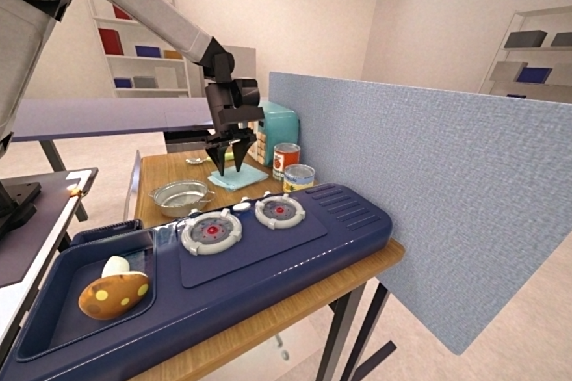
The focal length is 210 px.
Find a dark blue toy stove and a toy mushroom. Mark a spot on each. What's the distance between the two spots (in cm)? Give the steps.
Dark blue toy stove: pixel (225, 277), depth ≈ 24.3 cm
Toy mushroom: pixel (101, 302), depth ≈ 20.4 cm
Difference across the image ≈ 11.0 cm
Depth difference = 24.3 − 20.4 = 3.9 cm
Total distance = √(difference across the image² + depth difference²) = √(11.0² + 3.9²) = 11.7 cm
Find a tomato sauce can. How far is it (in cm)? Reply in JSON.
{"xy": [292, 153], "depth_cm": 50.3}
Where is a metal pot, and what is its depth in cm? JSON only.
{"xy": [169, 197], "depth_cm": 44.5}
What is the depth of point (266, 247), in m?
0.282
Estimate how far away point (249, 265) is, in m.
0.258
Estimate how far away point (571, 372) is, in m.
0.778
